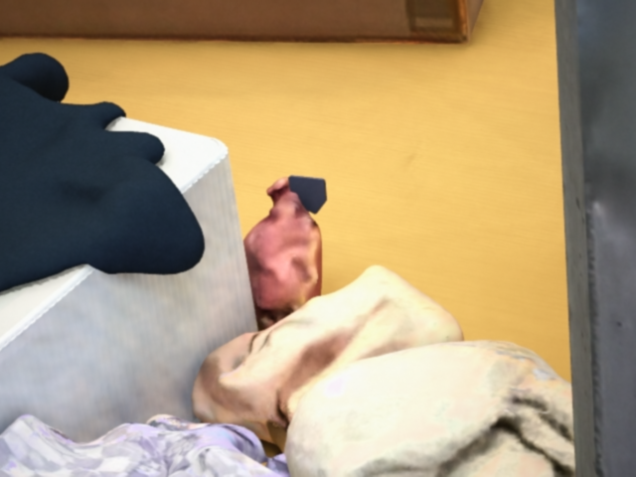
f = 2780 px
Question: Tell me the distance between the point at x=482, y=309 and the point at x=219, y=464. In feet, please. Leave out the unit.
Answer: 1.2

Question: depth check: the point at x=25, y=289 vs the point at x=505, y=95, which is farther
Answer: point at x=505, y=95

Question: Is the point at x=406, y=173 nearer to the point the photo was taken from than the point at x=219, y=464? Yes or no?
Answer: no

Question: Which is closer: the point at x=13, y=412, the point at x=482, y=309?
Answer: point at x=13, y=412

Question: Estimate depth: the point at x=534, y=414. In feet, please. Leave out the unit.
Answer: 5.3

